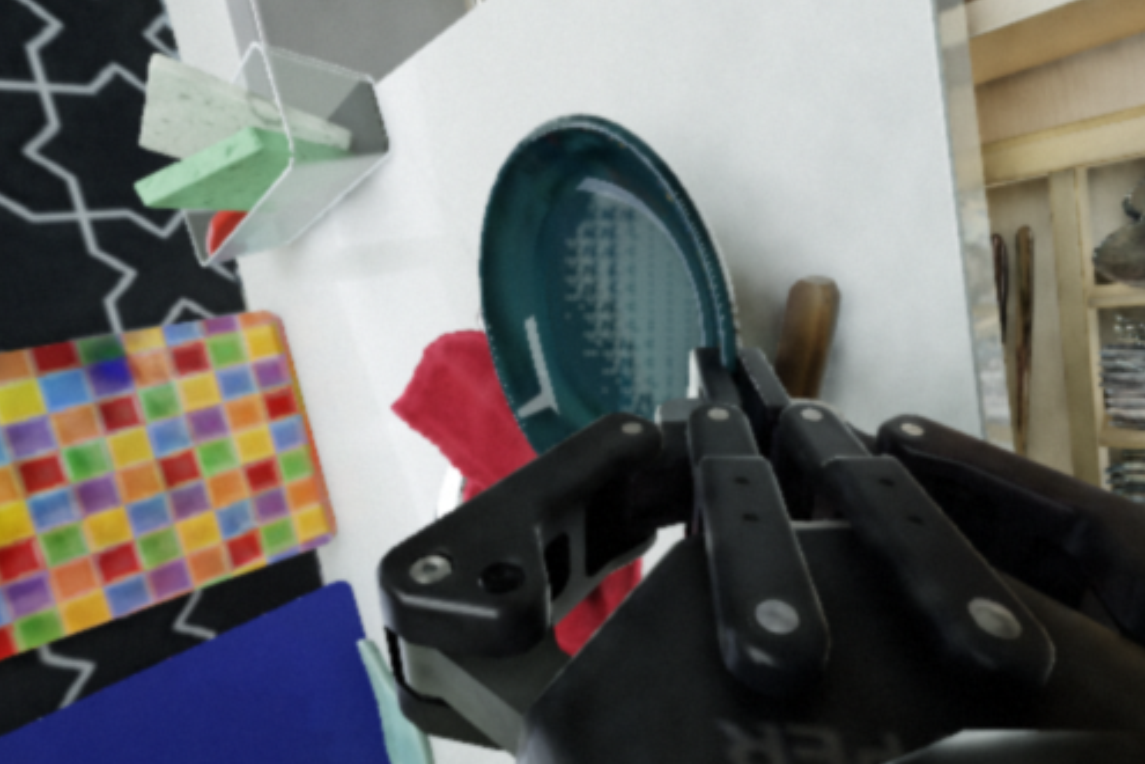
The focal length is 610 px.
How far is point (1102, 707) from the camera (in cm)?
6.7
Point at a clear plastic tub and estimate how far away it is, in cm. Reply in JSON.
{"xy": [322, 149], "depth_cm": 33.4}
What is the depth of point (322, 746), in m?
0.58
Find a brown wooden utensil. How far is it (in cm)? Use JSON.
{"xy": [813, 341], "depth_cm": 20.4}
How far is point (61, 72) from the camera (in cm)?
52.6
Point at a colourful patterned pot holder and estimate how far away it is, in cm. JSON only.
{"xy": [75, 531], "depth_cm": 48.9}
